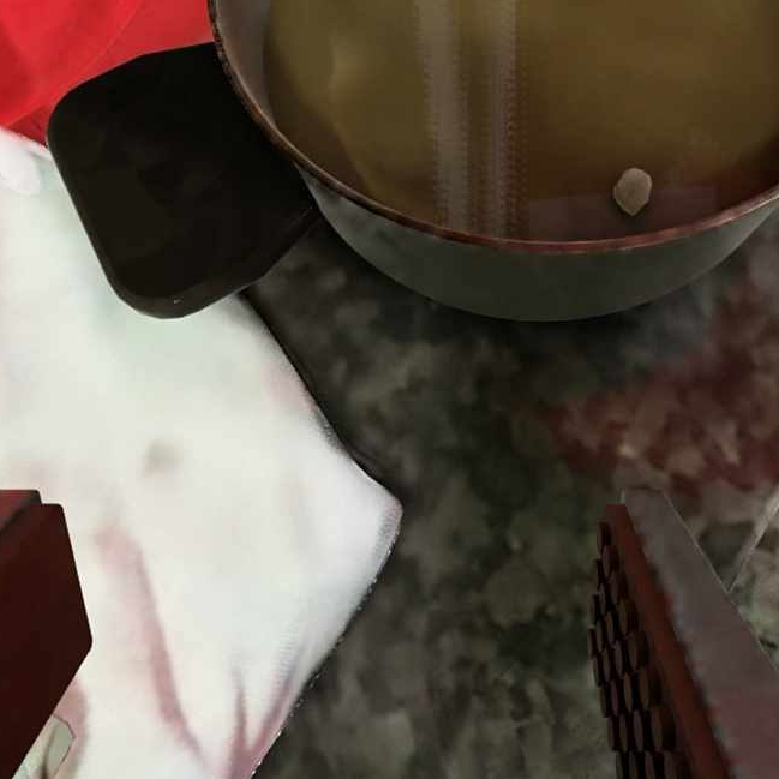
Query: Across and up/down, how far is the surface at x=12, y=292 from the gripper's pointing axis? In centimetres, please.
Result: left by 12 centimeters, then down by 1 centimeter
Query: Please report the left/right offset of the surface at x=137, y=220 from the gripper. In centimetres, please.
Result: left by 7 centimeters
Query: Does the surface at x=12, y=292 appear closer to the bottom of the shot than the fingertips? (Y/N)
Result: N
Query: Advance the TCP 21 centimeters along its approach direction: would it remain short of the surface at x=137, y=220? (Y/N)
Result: N
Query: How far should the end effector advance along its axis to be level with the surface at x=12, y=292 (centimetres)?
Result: 14 centimeters
